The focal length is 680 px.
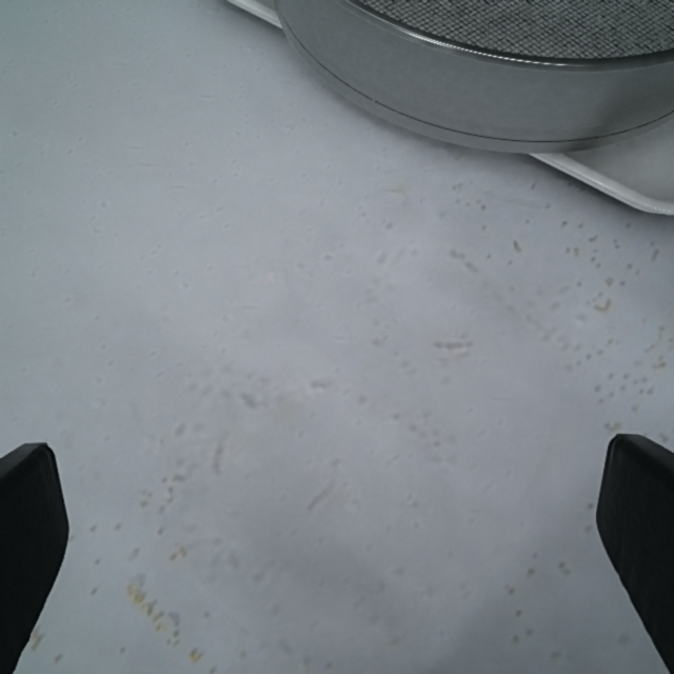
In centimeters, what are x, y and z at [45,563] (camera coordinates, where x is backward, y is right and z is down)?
(-11.8, -5.1, 3.9)

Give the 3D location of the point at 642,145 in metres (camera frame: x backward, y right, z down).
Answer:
(-0.273, 0.123, -0.077)

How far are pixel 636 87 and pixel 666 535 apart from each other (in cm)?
17.1

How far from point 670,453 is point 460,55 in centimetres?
14.7

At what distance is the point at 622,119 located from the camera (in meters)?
0.238

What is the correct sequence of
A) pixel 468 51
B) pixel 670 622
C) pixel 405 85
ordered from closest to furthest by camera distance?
pixel 670 622
pixel 468 51
pixel 405 85

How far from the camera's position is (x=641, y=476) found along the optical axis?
0.371ft

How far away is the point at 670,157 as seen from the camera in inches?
10.63

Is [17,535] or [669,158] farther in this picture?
[669,158]

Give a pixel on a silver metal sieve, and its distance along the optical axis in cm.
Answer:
(523, 104), 22.7 cm

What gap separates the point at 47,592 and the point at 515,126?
0.200 meters

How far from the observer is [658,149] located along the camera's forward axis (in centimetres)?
27.2

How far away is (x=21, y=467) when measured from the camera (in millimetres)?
112

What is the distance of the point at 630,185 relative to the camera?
10.38 inches

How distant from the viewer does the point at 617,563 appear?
123mm

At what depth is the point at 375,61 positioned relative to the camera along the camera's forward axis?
0.766ft

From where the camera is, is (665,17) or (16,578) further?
(665,17)

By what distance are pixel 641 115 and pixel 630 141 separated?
0.115 feet
